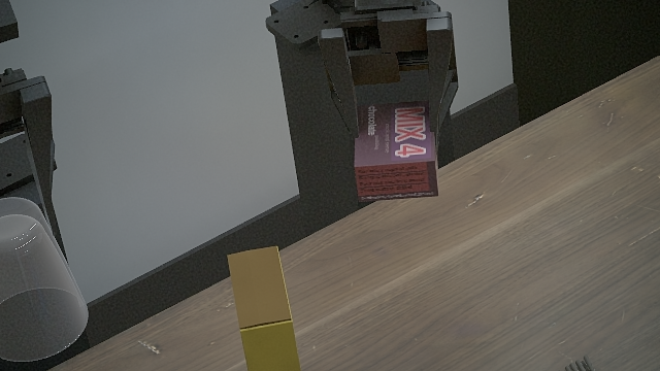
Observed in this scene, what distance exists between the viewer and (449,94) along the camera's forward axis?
168.0 centimetres

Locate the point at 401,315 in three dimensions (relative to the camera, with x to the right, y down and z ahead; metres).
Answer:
(0.066, 0.121, 1.825)

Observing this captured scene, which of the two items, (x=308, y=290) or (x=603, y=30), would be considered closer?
(x=308, y=290)

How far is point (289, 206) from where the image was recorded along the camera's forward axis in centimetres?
318.9

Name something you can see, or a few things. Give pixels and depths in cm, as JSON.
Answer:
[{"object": "purple pudding box", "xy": [388, 165], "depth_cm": 161.4}, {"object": "sugar box", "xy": [265, 323], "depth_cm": 159.4}]

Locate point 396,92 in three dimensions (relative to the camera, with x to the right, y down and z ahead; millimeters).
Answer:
(76, -106, 2239)

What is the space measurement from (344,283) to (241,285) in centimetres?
25.2

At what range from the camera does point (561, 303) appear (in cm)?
181.4

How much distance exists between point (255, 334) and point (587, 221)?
440 mm

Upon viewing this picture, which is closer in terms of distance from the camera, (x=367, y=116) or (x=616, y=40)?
(x=367, y=116)

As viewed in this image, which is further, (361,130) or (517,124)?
(517,124)

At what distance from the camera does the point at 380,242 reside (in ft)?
6.26

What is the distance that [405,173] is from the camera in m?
1.62

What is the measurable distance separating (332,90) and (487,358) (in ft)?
0.94

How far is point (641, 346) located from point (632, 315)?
4.1 cm

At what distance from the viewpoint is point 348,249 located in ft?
6.25

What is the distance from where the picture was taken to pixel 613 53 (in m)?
3.21

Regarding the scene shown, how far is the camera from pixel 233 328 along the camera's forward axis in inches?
72.35
